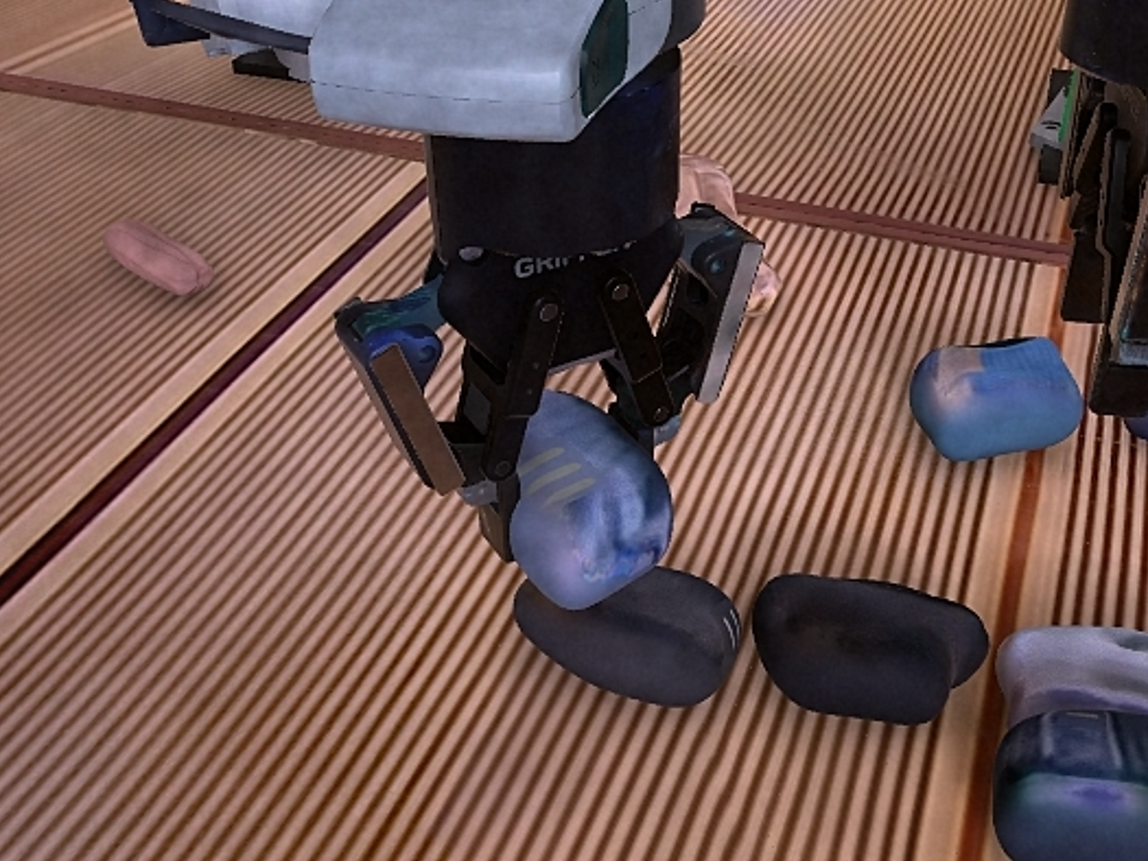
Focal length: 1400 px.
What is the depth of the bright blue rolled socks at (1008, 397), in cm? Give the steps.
Physical size ≈ 7.9 cm
Endpoints: (912, 409), (1079, 389)
Apparent size = √((1079 − 912)² + (409 − 389)²) = 168 px
Distance from the camera = focal length × physical size / apparent size = 1400 × 7.9 / 168 = 65.8 cm
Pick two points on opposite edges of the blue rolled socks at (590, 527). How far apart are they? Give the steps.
Physical size ≈ 7.1 cm
Endpoints: (581, 609), (604, 411)
Apparent size = √((604 − 581)² + (609 − 411)²) = 199 px
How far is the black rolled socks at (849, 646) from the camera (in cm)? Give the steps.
Physical size ≈ 8.7 cm
Endpoints: (752, 633), (981, 665)
Apparent size = √((981 − 752)² + (665 − 633)²) = 231 px
Distance from the camera = focal length × physical size / apparent size = 1400 × 8.7 / 231 = 52.7 cm
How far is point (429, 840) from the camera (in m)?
0.48
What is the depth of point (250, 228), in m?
0.85
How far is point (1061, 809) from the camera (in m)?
0.45
